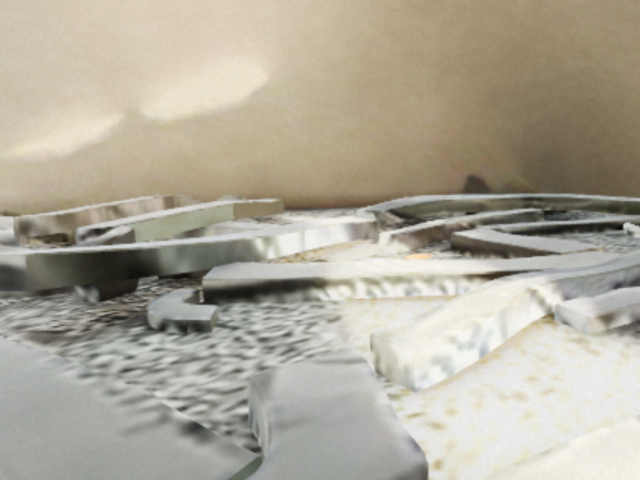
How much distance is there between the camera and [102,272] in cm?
37.0

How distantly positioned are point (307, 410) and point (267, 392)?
26 millimetres

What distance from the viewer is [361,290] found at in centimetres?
41.4

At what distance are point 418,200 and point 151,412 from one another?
0.661 metres

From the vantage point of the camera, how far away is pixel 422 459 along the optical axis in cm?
15.1

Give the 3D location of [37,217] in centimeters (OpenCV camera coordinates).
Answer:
(-28.6, -2.4, 62.3)

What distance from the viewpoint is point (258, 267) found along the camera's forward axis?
45.5cm

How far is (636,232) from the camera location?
675 mm

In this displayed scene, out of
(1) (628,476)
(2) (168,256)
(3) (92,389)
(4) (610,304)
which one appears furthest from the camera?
(2) (168,256)

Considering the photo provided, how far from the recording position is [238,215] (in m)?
0.736

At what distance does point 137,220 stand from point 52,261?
0.784 ft

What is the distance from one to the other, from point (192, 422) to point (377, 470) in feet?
0.256

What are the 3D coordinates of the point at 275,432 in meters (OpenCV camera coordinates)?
(-0.013, 0.061, 0.184)

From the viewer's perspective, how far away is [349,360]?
247 mm

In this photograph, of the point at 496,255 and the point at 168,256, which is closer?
the point at 168,256

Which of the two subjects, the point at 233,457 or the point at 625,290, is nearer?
the point at 233,457

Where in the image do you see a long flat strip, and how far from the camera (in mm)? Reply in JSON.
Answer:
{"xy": [482, 319], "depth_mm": 289}

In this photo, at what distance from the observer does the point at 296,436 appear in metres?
0.179
